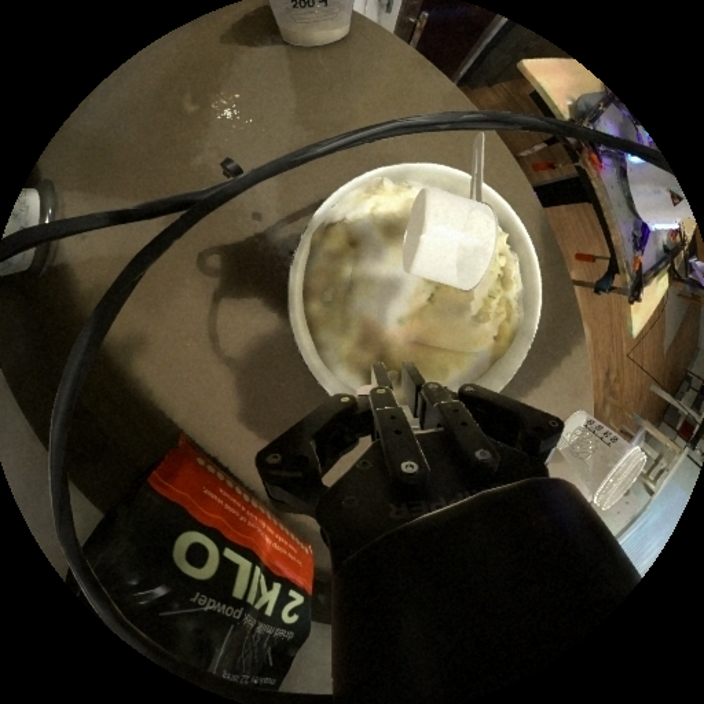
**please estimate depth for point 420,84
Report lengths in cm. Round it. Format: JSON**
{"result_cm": 13}

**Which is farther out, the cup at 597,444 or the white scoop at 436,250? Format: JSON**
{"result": "cup"}

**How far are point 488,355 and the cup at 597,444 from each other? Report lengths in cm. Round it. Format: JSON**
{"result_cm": 24}

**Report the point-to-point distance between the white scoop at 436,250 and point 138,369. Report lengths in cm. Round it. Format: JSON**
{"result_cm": 31}

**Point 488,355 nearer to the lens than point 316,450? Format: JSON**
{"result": false}

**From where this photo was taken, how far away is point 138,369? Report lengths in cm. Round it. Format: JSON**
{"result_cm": 21}

